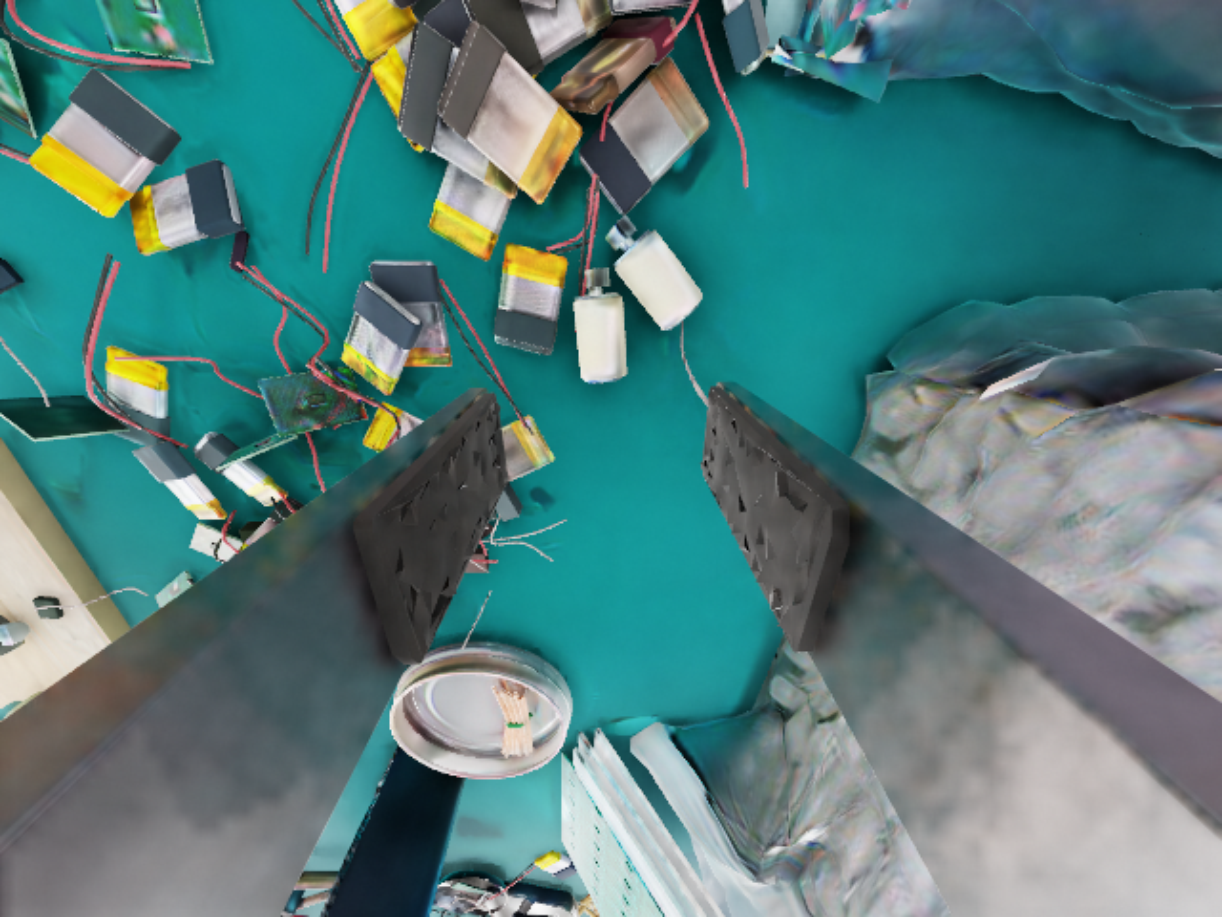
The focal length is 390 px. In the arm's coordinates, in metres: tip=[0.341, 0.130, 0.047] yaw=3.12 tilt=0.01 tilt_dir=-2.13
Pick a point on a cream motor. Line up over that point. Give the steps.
Cream motor: pixel (610, 321)
Going straight down, the gripper lands at: (603, 381)
Gap right in the picture ≈ 0.003 m
Gap up in the picture ≈ 0.022 m
Picture right, in the arm's axes = (cos(yaw), sin(yaw)) = (cos(3.12), sin(3.12)) = (-1.000, 0.022)
Picture up, in the arm's axes = (-sin(yaw), cos(yaw)) = (-0.022, -1.000)
Move = gap right × picture right + gap up × picture up = 0.003 × (-1.000, 0.022) + 0.022 × (-0.022, -1.000) = (-0.003, -0.022) m
Target = tip + move = (0.341, 0.130) + (-0.003, -0.022) = (0.338, 0.108) m
Length of the move = √((-0.003)² + (-0.022)²) = 0.022 m
Already lined up (within 0.02 m)? 0.022 ≥ 0.02, so no
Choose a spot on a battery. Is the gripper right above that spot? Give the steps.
Battery: pixel (537, 329)
Going straight down, the gripper lands at: (603, 381)
Gap right in the picture ≈ -0.021 m
Gap up in the picture ≈ 0.019 m
Picture right, in the arm's axes = (cos(yaw), sin(yaw)) = (cos(3.12), sin(3.12)) = (-1.000, 0.022)
Picture up, in the arm's axes = (-sin(yaw), cos(yaw)) = (-0.022, -1.000)
Move = gap right × picture right + gap up × picture up = -0.021 × (-1.000, 0.022) + 0.019 × (-0.022, -1.000) = (0.021, -0.019) m
Target = tip + move = (0.341, 0.130) + (0.021, -0.019) = (0.362, 0.111) m
Length of the move = √(0.021² + (-0.019)²) = 0.028 m
Lined up (within 0.02 m)? 0.028 ≥ 0.02, so no
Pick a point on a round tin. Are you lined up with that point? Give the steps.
Round tin: pixel (495, 725)
Going straight down, the gripper lands at: (603, 381)
Gap right in the picture ≈ -0.066 m
Gap up in the picture ≈ -0.192 m
Picture right, in the arm's axes = (cos(yaw), sin(yaw)) = (cos(3.12), sin(3.12)) = (-1.000, 0.022)
Picture up, in the arm's axes = (-sin(yaw), cos(yaw)) = (-0.022, -1.000)
Move = gap right × picture right + gap up × picture up = -0.066 × (-1.000, 0.022) + (-0.192) × (-0.022, -1.000) = (0.070, 0.191) m
Target = tip + move = (0.341, 0.130) + (0.070, 0.191) = (0.411, 0.321) m
Length of the move = √(0.070² + 0.191²) = 0.203 m
Lined up (within 0.02 m)? 0.203 ≥ 0.02, so no
